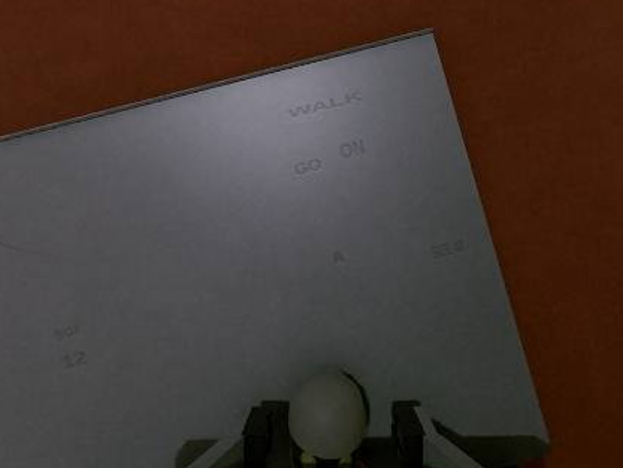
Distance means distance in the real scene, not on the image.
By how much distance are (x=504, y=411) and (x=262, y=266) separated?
0.521 ft

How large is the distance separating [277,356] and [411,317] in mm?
77

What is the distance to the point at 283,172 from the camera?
127 mm

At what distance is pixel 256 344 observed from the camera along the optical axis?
0.444ft

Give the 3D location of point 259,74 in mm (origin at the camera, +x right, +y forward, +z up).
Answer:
(-27, 122, 86)

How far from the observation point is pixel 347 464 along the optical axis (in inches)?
4.06

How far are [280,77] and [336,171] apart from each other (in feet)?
0.194

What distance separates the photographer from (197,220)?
13.1 centimetres

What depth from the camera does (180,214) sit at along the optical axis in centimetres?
13.1

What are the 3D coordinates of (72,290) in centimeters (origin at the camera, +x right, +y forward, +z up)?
(-12.5, 13.6, -2.9)

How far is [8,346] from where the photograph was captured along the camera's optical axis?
0.457 feet

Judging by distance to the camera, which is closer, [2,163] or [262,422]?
[262,422]

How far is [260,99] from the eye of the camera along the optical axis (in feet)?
0.408

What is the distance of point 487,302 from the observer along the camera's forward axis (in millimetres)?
130

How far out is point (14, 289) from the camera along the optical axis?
0.449ft

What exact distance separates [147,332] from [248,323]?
54mm

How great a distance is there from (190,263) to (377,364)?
11.6 centimetres

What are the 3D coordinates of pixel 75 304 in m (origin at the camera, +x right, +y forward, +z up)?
(-0.124, 0.137, -0.036)

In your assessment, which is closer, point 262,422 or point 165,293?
point 262,422

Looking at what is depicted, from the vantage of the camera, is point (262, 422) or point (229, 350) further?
point (229, 350)

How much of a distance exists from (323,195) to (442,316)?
9.5 cm
